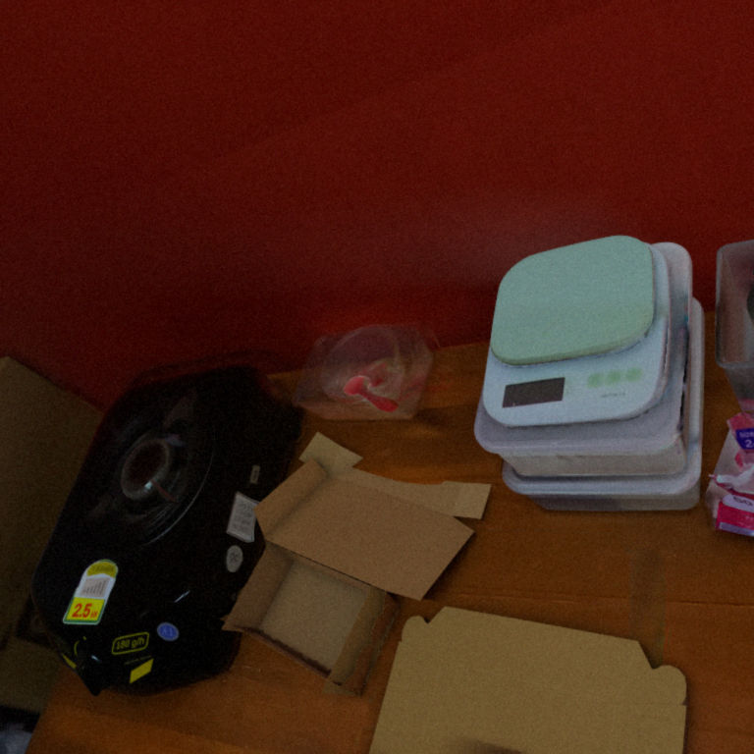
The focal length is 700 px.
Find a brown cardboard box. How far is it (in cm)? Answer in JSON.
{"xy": [385, 512], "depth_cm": 77.5}
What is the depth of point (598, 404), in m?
0.543
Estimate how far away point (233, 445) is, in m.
0.845
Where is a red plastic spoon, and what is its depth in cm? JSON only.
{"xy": [358, 388], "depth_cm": 82.3}
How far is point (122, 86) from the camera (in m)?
0.645
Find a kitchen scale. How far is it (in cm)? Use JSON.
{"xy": [575, 350], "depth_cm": 56.8}
